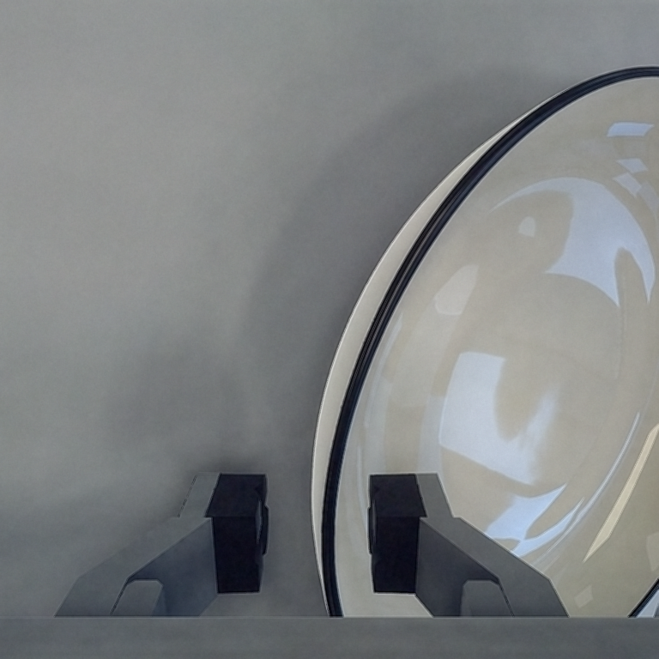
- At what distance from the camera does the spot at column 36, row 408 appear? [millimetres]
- about 101mm
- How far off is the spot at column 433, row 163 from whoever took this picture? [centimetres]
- about 13.5cm
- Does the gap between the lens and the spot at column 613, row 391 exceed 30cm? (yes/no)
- no
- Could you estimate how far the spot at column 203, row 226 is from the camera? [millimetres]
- about 109mm
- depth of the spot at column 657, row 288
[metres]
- about 0.186m
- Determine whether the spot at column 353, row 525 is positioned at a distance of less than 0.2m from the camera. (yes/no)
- yes
